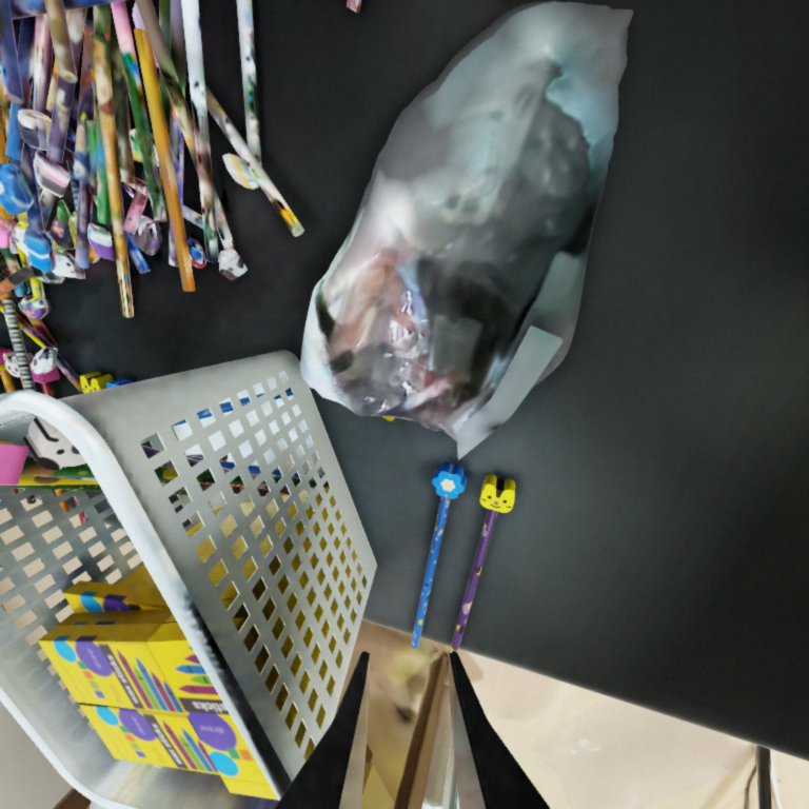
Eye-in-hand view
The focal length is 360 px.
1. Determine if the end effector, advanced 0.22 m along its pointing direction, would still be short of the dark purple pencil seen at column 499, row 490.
No
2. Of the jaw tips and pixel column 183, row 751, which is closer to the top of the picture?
The jaw tips
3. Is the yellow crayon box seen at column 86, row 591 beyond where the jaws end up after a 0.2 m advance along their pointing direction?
No
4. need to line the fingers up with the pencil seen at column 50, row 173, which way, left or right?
Left
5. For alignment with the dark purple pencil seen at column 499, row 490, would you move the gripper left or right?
Right
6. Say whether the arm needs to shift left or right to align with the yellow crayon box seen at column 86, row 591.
Left
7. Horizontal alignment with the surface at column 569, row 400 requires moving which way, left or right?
Right
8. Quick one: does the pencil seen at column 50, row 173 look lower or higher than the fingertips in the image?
Higher
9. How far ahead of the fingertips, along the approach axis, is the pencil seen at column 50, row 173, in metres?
0.112 m
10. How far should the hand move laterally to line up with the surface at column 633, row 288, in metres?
0.124 m to the right
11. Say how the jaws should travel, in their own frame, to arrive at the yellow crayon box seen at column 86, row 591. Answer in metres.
0.204 m to the left, 0.027 m down, 0.098 m forward
